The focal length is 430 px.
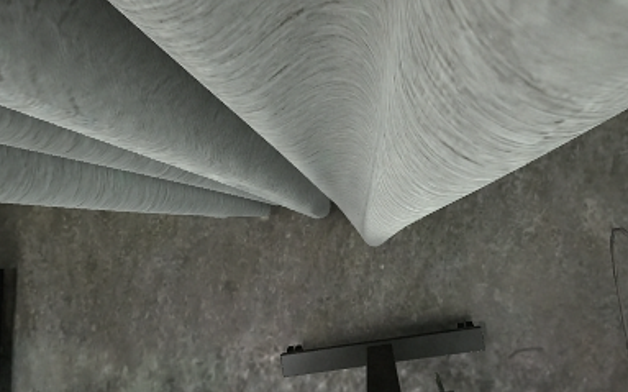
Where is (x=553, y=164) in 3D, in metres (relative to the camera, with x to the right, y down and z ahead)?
(0.755, -0.098, 1.313)

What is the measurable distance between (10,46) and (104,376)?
62.25 inches

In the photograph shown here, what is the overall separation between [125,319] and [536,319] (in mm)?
1360

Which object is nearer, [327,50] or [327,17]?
[327,17]

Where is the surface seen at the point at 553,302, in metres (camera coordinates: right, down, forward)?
(0.754, 0.335, 1.299)

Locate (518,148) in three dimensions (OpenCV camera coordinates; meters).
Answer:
(0.067, -0.015, 0.136)

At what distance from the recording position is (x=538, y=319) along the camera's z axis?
1.303m

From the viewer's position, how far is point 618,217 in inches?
50.48

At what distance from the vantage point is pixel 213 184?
0.764 meters

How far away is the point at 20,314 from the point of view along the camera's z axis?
153.0 centimetres

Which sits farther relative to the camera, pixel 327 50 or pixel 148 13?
pixel 327 50

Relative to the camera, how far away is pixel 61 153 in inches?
16.10

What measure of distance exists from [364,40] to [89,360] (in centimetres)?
161.6

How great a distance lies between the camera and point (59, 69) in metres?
0.214

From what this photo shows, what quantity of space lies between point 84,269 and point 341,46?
1.516 meters

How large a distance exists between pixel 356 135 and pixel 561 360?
1.253 meters

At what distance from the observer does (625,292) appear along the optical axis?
1272 mm

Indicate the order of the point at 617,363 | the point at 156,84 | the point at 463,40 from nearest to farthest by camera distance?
the point at 463,40 → the point at 156,84 → the point at 617,363

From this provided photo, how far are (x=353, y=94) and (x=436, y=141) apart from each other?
0.187 meters

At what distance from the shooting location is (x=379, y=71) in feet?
0.872

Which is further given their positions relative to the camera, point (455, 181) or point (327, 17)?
point (327, 17)

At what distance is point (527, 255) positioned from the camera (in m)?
1.314

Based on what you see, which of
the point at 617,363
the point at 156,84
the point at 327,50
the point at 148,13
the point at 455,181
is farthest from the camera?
the point at 617,363
